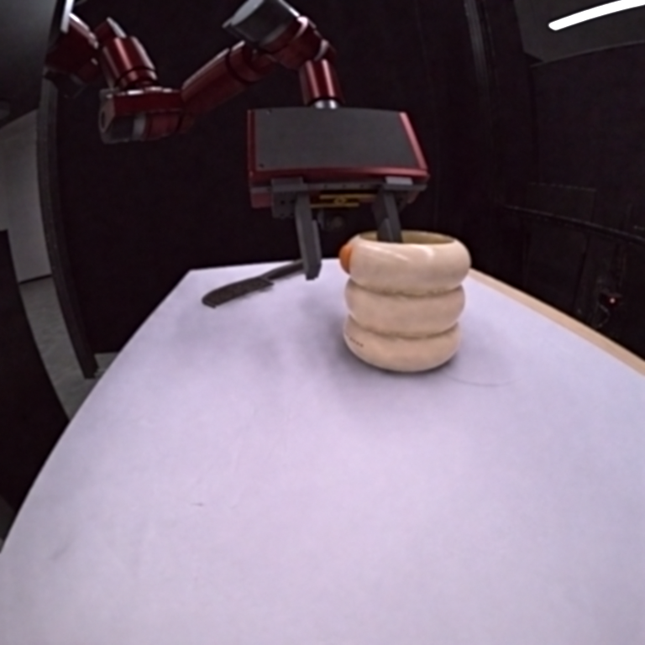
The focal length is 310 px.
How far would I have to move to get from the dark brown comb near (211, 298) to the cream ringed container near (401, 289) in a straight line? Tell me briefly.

Best guess: 28.7 centimetres.

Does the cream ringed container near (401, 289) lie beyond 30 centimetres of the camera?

Nope

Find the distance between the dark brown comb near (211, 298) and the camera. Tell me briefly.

I'd estimate 41.1 centimetres.

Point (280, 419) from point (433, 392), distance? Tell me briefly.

That's roughly 10.9 centimetres.

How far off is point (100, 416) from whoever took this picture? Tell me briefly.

Its depth is about 18.5 centimetres.

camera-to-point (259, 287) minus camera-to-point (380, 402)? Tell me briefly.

Depth difference is 23.5 centimetres.

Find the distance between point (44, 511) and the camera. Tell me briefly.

10.3 centimetres, roughly.

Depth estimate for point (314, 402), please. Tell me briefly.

Estimated at 21.0 centimetres.

